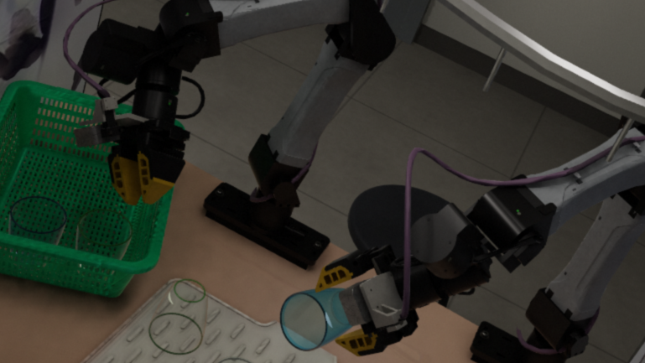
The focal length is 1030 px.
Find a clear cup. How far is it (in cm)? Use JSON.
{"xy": [189, 316], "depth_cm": 132.3}
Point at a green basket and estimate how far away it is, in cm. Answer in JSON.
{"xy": [24, 108], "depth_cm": 157.4}
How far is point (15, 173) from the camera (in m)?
1.538
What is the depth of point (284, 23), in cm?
134.9
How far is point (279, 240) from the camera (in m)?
1.571
